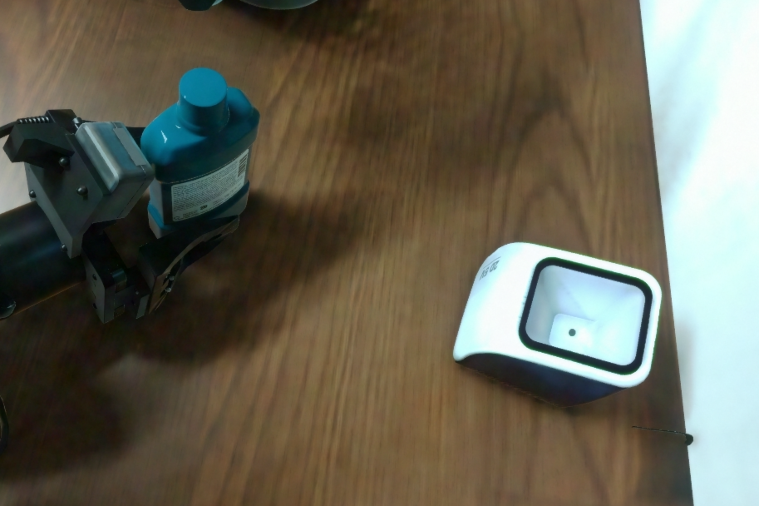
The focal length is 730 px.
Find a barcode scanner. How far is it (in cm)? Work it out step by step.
Pixel: (603, 331)
Edge pixels: (466, 305), (653, 352)
Size in pixels = √((653 − 466)² + (352 − 305)²) = 193 px
Actual size ≈ 13.2 cm
Distance = focal length × actual size ÷ size in pixels = 730 × 13.2 ÷ 193 = 49.9 cm
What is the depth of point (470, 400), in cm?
52.8
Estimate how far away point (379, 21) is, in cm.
67.0
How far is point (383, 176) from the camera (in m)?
0.597
